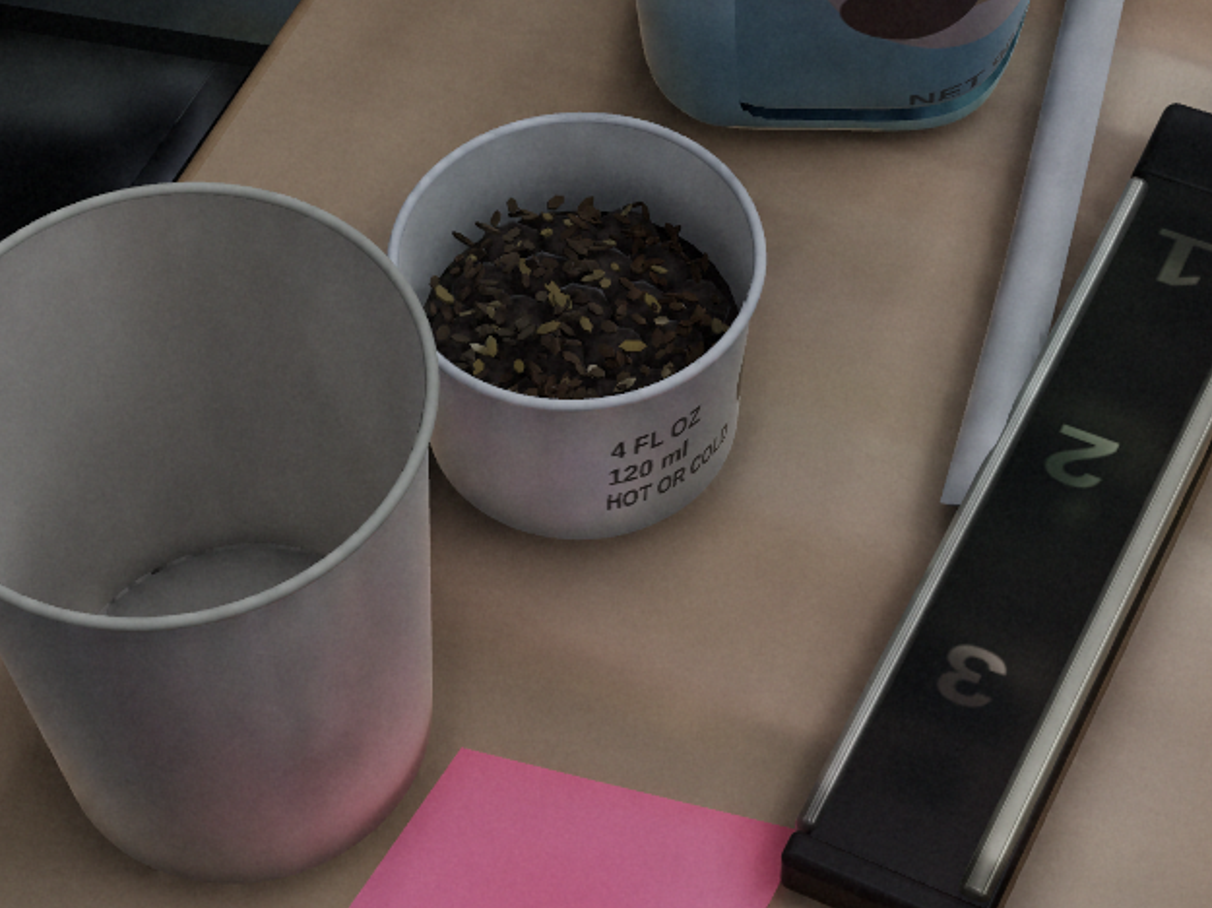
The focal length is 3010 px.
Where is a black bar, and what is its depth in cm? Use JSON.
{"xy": [933, 767], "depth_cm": 60.9}
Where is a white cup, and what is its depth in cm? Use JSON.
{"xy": [222, 443], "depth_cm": 63.7}
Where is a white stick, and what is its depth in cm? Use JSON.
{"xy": [991, 389], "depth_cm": 65.9}
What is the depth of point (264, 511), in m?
0.66
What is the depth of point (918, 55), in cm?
68.8
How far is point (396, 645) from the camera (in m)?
0.58
